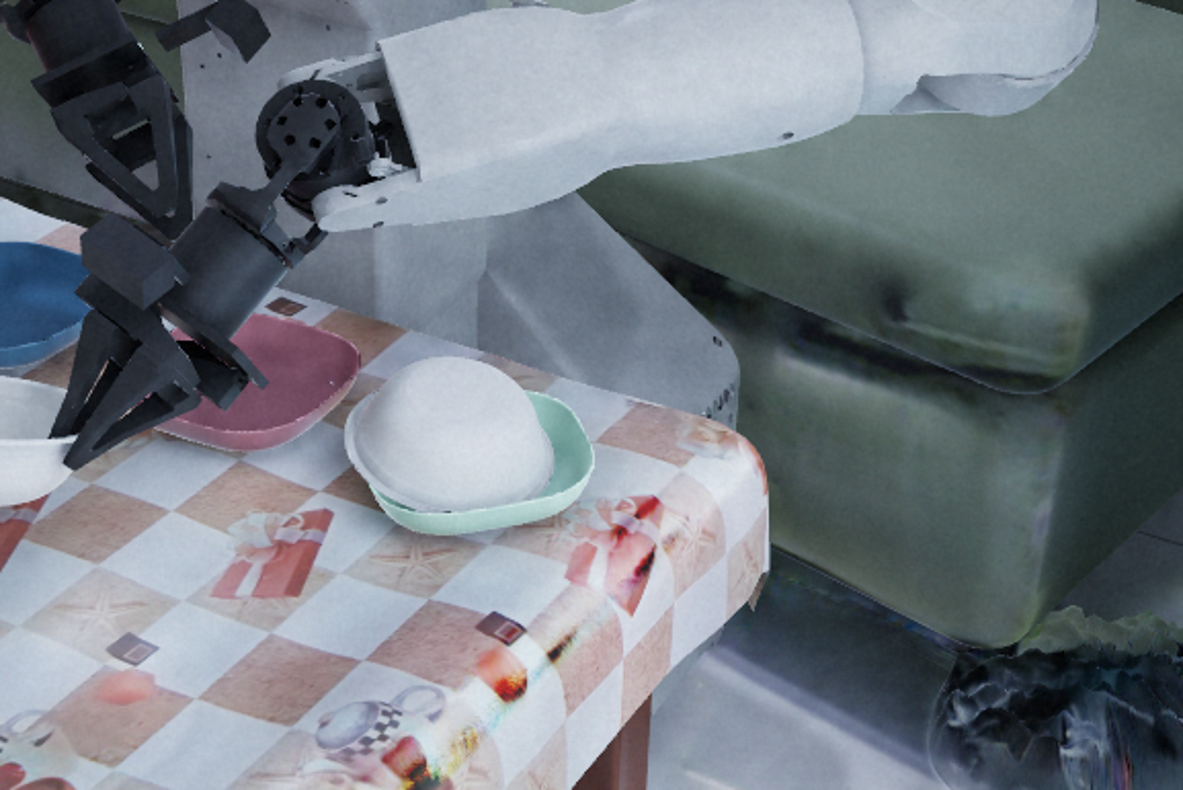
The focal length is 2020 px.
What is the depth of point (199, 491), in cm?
128.5
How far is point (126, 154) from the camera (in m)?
1.267
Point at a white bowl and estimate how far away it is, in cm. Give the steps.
Position in the image: (437, 454)
Opposite edges: (344, 435), (544, 435)
Size in pixels = 544 - 344 = 200 px
Real size ≈ 12.7 cm
Depth = focal length * real size / size in pixels = 2020 * 12.7 / 200 = 128.3 cm
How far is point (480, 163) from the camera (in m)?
1.120
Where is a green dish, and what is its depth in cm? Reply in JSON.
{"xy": [564, 446], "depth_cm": 133.5}
